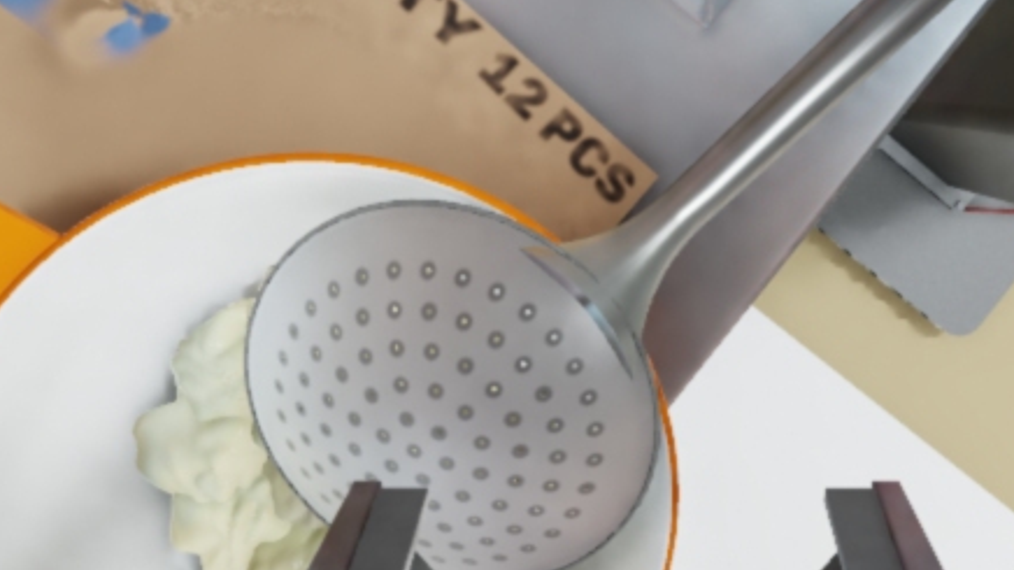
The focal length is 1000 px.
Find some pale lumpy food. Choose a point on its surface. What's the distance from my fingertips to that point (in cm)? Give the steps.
Where the fingertips would meet: pixel (627, 506), depth ~ 16.5 cm
Pale lumpy food: pixel (233, 522), depth ~ 31.1 cm
Forward = object depth - fingertip depth = 31.1 - 16.5 = 14.6 cm
Right of the fingertips ~ -12.4 cm
Down from the fingertips ~ 5.6 cm
Straight-line distance = sqrt(forward**2 + right**2 + down**2) = sqrt(14.6**2 + (-12.4)**2 + 5.6**2) = 20.0 cm
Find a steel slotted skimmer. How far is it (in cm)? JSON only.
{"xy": [605, 291], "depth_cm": 26.7}
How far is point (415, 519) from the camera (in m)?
0.148
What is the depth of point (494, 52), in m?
0.332
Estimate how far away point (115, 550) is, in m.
0.310
